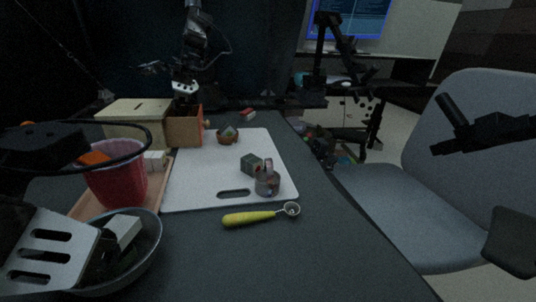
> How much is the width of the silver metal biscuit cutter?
0.055m
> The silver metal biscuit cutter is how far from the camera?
0.411m
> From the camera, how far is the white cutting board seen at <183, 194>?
0.419m
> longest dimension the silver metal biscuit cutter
0.082m
